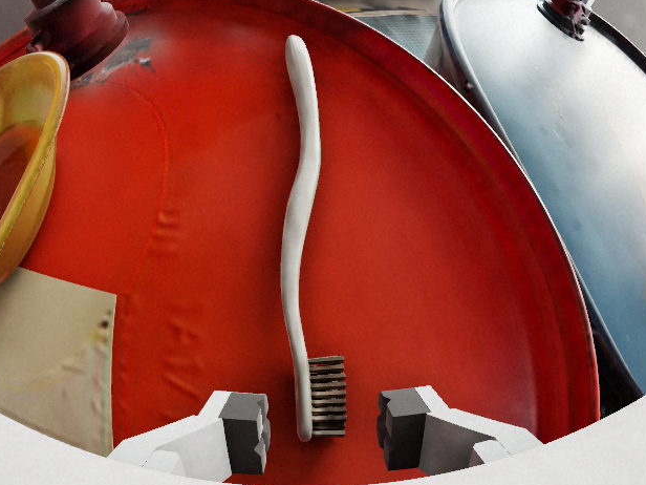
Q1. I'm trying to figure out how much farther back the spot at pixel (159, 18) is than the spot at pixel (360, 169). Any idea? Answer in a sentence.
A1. Behind the spot at pixel (360, 169), at a greater camera distance, sits the spot at pixel (159, 18), by 4 centimeters.

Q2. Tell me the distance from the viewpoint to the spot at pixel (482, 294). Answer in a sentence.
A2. Seen from the camera, the spot at pixel (482, 294) lies at a depth of 11 centimeters.

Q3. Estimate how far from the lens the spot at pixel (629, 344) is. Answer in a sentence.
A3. Looking through the camera, the spot at pixel (629, 344) is about 12 centimeters away.

